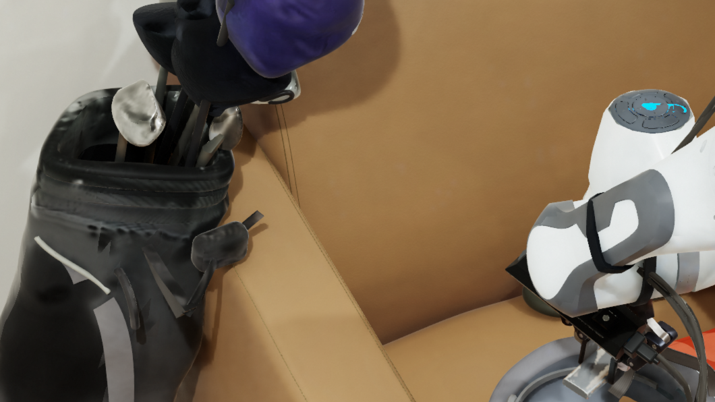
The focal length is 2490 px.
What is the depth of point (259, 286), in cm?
248.6
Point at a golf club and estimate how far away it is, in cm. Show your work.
Location: (299, 35)
Edges: (213, 9), (281, 91)
Size in the image = √((281 − 213)² + (91 − 9)²) = 107 px
Real size ≈ 10.1 cm
Distance = focal length × real size ÷ size in the image = 2490 × 10.1 ÷ 107 = 235.0 cm
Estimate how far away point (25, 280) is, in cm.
257.5
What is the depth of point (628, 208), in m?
1.996
